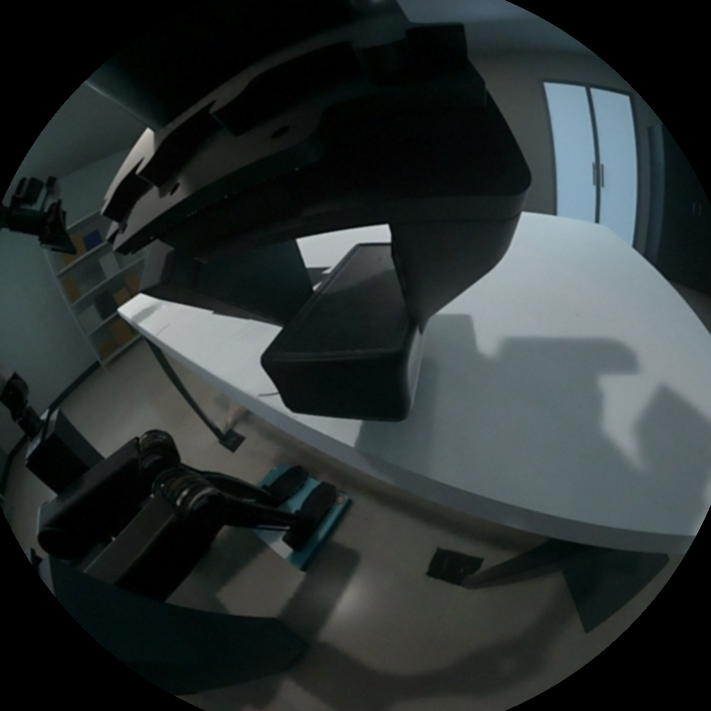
**Question:** the point at (223, 205) or the black rectangular box at (313, 369) nearer to camera
Use a full sentence.
**Answer:** Of the point at (223, 205) and the black rectangular box at (313, 369), the camera is closer to the point at (223, 205).

**Question:** From this vantage point, how far off is the point at (150, 524), in m? Use a full sentence.
**Answer:** Measured from the camera, the point at (150, 524) is 0.276 m away.

**Question:** For the point at (196, 387) and the point at (244, 475), how much farther from the camera is the first, in m? Use a full sentence.
**Answer:** How much farther the point at (196, 387) is than the point at (244, 475) from the camera: 0.585 m.

**Question:** I want to know how far the point at (198, 303) is from the camera. Measure in m. Use a full sentence.
**Answer:** The point at (198, 303) appears at a camera distance of 0.073 m.

**Question:** The point at (346, 303) is how far from the camera, in m? Use a full sentence.
**Answer:** From where the picture was taken, the point at (346, 303) is about 0.108 m away.

**Question:** Can you tell how far the point at (509, 414) is from the camera, in m? Use a full sentence.
**Answer:** The point at (509, 414) is at a depth of 0.117 m.

